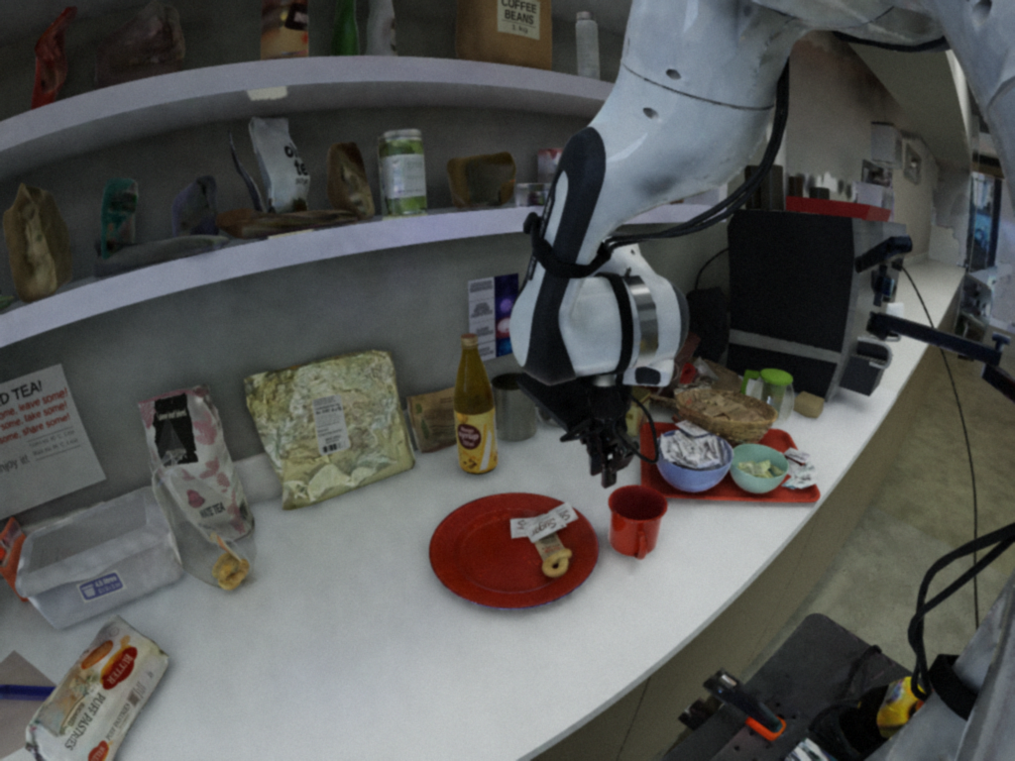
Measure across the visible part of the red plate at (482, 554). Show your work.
Real size ≈ 25.5 cm
Opposite edges: (429, 550), (598, 550)
Size in the image = 598 - 429 = 169 px
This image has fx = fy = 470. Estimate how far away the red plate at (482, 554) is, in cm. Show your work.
Distance from the camera = focal length * real size / size in the image = 470 * 25.5 / 169 = 70.9 cm
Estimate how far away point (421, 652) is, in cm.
52.7
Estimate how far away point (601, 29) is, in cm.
89.2
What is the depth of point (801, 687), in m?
0.396
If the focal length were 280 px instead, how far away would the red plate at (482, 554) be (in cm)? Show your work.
Distance from the camera = focal length * real size / size in the image = 280 * 25.5 / 169 = 42.2 cm
